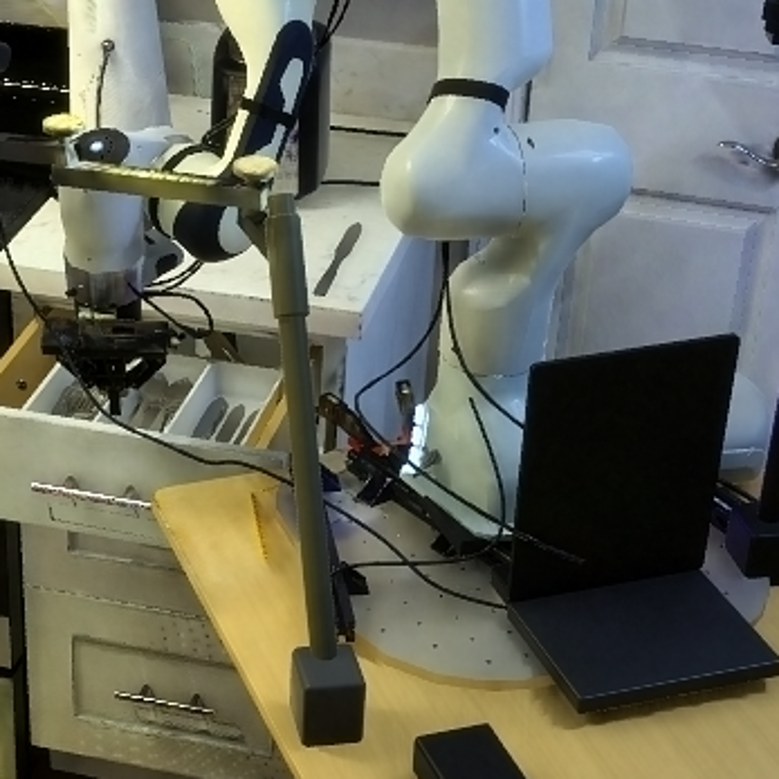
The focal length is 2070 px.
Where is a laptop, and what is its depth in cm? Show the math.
Location: (647, 474)
Edges: (607, 352), (653, 700)
Size in the image = sqrt((653 - 607)^2 + (700 - 352)^2) = 351 px
True size ≈ 33.1 cm
Distance from the camera = focal length * true size / size in the image = 2070 * 33.1 / 351 = 195.2 cm
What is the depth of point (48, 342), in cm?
219.5
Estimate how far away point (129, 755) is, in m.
3.061
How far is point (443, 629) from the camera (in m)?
2.067
